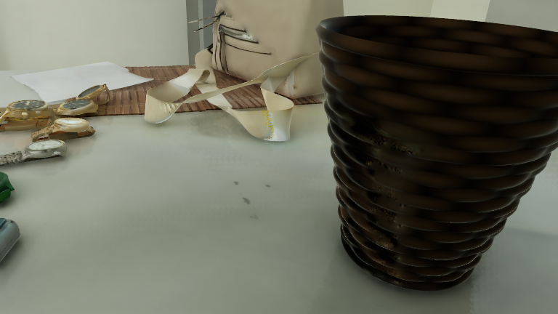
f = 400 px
### distance camera the white paper towel located at (x=118, y=78)
(Unit: cm)
About 76.4 centimetres

### Quick one: depth of the gold mesh band watch located at (x=94, y=91) (cm)?
About 61.4 centimetres

### Which is nearer to the camera, would you say: pixel (x=108, y=78) or the rose gold watch located at (x=67, y=129)?
The rose gold watch located at (x=67, y=129)

### Is the beige handbag located at (x=260, y=41) in front of the dark brown woven basket located at (x=415, y=121), as seen from the camera?
No

### Where along the depth axis is the silver watch located at (x=32, y=148), counting from the camera (cm)?
About 45.5 centimetres

